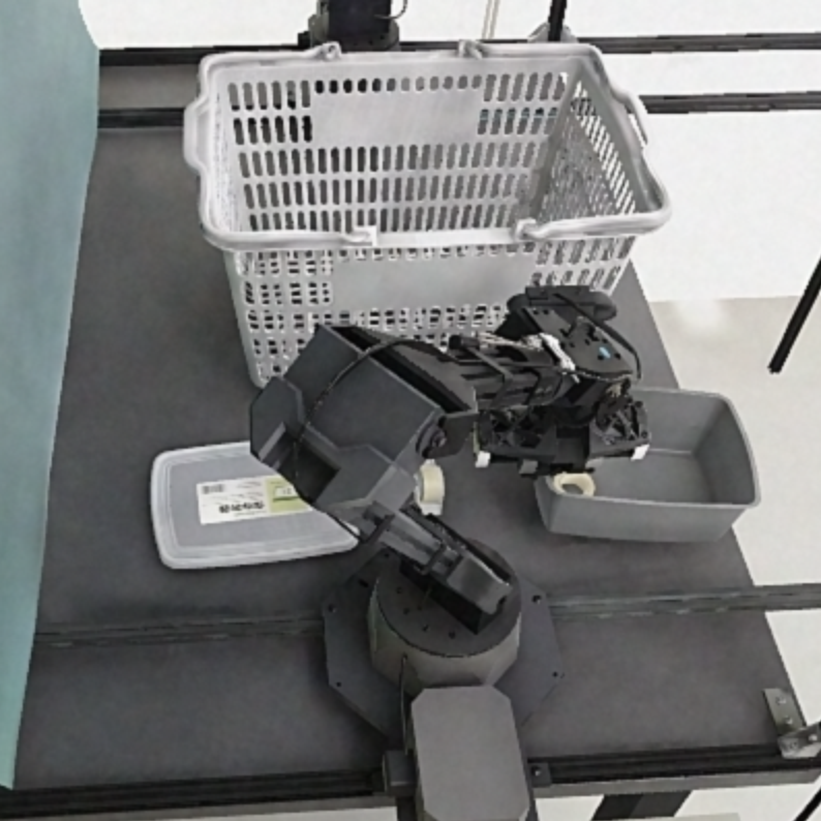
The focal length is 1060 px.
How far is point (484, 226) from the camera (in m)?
1.398
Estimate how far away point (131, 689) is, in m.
0.972
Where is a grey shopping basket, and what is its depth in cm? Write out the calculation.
Position in the image: (476, 276)
Opposite edges: (200, 228), (657, 137)
Apparent size = √((657 - 200)² + (228 - 137)²) = 466 px
Real size ≈ 47.5 cm
Depth = focal length · real size / apparent size = 1060 · 47.5 / 466 = 108.0 cm
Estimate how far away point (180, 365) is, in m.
1.232
